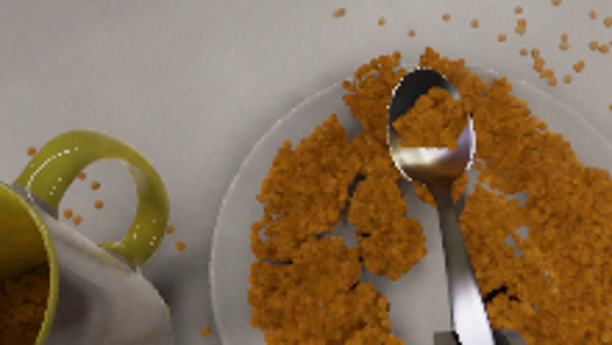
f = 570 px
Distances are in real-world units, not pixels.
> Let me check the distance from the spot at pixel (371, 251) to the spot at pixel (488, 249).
Approximately 5.0 centimetres.
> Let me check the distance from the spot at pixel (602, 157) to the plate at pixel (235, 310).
Approximately 17.3 centimetres.
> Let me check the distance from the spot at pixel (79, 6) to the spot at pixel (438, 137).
Approximately 22.8 centimetres.
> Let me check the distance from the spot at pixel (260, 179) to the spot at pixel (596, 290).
Approximately 15.4 centimetres.
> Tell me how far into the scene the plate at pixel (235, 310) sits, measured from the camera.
Approximately 23.6 centimetres.
